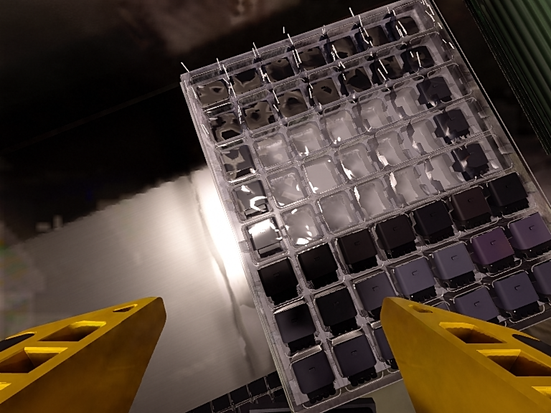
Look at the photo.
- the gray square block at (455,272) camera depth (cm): 27.7
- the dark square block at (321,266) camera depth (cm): 28.1
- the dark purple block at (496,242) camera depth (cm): 28.0
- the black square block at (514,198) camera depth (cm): 29.1
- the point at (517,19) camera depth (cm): 23.6
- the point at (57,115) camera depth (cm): 38.5
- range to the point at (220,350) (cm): 34.9
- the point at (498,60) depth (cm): 26.8
